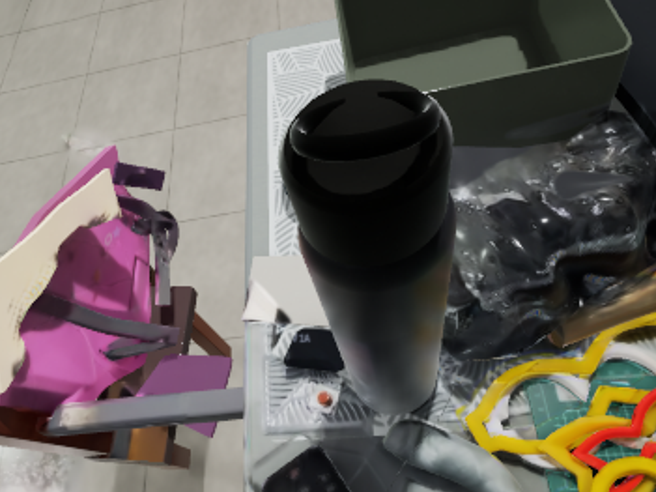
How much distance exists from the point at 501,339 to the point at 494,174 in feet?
0.385

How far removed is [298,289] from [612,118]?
28.7cm

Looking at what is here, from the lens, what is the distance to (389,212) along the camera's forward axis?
154 millimetres

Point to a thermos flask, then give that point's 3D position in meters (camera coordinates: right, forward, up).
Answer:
(395, 348), at (0.033, 0.254, -0.051)

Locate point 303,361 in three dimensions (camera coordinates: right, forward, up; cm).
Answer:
(-1.9, 40.4, -9.2)

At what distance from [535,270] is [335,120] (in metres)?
0.212

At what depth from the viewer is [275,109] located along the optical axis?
1.874 ft

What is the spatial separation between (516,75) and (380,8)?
0.737ft

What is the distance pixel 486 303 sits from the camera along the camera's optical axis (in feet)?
1.134

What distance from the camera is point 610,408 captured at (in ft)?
1.219

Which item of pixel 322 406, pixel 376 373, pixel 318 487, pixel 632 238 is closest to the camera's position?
pixel 376 373

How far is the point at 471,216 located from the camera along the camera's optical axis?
0.361 meters

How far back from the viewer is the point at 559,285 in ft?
1.130

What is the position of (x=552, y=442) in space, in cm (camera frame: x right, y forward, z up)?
(15.3, 35.7, -13.3)

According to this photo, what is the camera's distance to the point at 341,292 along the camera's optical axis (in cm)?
20.3

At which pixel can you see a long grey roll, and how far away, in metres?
[438,455], 0.350 metres

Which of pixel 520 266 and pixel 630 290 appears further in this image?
pixel 630 290

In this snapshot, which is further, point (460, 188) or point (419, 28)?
point (419, 28)

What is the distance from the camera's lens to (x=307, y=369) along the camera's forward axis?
402 mm
